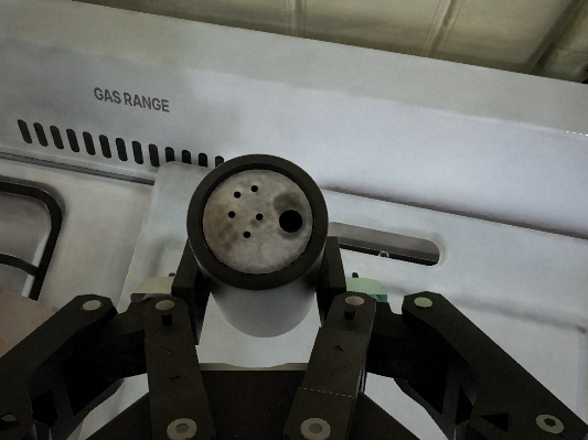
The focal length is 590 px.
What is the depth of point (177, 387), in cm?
13.0
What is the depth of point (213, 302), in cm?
34.5
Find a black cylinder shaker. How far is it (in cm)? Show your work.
Pixel: (254, 265)
Endpoints: (186, 229), (321, 258)
Apparent size = √((321 − 186)² + (258 − 229)²) = 138 px
Physical size ≈ 3.6 cm
Depth = focal length × physical size ÷ apparent size = 590 × 3.6 ÷ 138 = 15.4 cm
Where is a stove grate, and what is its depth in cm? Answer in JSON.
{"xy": [12, 261], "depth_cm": 37.2}
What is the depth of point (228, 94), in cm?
33.3
